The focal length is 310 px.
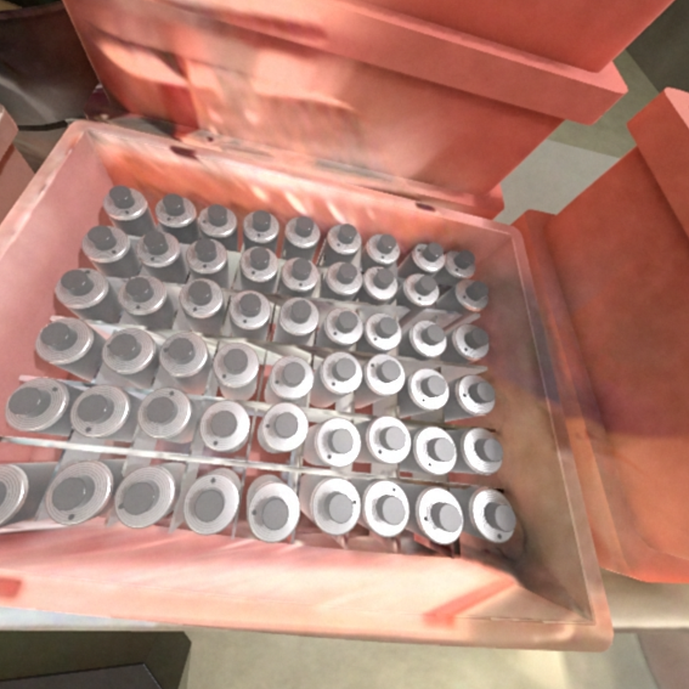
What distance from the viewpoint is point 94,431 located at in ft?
0.601

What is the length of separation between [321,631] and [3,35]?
17.30 inches

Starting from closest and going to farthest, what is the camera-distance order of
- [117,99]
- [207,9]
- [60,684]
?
[207,9], [117,99], [60,684]

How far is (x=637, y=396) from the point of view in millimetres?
239

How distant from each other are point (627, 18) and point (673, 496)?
0.287 metres

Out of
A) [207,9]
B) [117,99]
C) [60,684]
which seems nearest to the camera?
[207,9]

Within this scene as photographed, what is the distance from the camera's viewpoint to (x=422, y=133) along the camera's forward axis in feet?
0.823

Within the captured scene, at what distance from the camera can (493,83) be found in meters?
0.206

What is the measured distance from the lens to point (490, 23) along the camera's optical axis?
18.7 cm

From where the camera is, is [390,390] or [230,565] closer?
[230,565]

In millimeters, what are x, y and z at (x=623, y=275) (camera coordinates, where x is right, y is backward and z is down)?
(198, -249, -54)

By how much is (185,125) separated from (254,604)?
1.126 feet

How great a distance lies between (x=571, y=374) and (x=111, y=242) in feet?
1.233

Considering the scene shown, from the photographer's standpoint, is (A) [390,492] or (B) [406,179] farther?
(B) [406,179]

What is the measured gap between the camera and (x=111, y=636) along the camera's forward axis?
664 millimetres

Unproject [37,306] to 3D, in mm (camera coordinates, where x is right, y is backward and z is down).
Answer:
(-230, -198, -29)

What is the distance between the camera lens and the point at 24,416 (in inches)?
6.64

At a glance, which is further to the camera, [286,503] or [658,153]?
[658,153]

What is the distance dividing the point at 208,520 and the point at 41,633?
3.011 ft

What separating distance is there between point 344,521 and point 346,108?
11.75 inches

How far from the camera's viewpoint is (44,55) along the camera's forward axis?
0.200 m

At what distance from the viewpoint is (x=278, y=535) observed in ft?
0.659

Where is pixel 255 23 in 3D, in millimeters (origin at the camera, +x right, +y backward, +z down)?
(-58, -167, -201)
